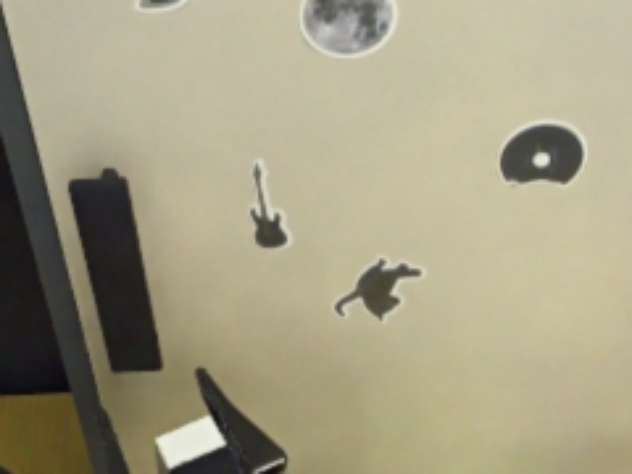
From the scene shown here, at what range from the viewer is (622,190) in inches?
27.42

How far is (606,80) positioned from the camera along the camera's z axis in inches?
25.57

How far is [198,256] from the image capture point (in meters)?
0.720

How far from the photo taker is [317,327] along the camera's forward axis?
0.760 metres

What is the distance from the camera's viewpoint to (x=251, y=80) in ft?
2.112

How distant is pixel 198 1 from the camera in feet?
2.014

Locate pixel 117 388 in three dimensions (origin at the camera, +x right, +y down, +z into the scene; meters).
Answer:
(-0.125, 0.096, 0.791)

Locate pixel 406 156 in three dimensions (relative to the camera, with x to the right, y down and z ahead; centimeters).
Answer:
(4.8, -4.2, 67.8)

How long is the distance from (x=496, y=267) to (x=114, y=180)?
229 millimetres

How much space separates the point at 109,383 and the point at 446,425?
0.719 ft

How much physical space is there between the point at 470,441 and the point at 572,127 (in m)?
0.253

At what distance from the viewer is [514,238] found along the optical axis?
717mm

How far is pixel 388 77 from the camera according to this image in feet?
2.116

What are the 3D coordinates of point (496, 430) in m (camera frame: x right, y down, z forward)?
(0.118, 0.126, 0.825)

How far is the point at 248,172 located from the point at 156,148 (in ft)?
0.167

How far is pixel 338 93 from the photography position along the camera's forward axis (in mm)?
650
